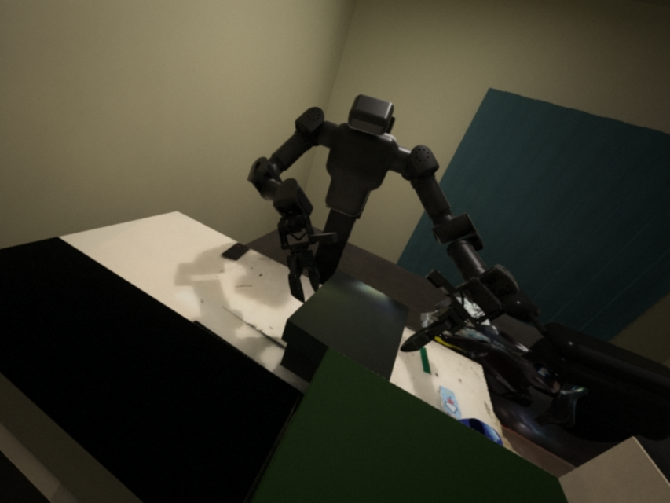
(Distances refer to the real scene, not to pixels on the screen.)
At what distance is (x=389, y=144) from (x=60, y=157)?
141.0cm

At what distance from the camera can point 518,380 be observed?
1.335 m

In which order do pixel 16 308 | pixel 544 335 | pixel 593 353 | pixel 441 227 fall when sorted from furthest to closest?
pixel 593 353
pixel 544 335
pixel 441 227
pixel 16 308

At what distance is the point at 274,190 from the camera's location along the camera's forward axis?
810 mm

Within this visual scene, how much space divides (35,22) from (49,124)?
33.6 cm

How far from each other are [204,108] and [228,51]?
1.295 feet

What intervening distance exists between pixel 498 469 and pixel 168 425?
1.302 feet

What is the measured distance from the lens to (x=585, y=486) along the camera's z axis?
578 millimetres

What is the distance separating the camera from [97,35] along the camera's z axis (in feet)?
3.030

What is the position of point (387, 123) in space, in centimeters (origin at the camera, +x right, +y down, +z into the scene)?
(17.4, -45.0, 85.9)

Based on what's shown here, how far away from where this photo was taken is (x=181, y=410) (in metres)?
0.317

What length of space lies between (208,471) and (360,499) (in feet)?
0.622

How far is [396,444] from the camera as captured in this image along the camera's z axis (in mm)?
266

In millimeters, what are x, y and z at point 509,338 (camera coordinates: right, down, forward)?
(896, 448, 1343)

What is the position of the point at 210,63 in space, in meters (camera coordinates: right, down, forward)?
(-0.784, -1.168, 1.427)

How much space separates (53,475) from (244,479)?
1.460 feet

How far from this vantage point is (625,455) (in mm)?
541

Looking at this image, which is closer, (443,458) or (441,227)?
(443,458)

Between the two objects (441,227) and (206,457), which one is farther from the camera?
(441,227)

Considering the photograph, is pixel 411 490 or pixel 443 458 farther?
pixel 443 458

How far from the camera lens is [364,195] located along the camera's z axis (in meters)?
1.075

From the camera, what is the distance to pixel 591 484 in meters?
0.569

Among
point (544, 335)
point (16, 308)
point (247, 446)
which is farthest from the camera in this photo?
point (544, 335)
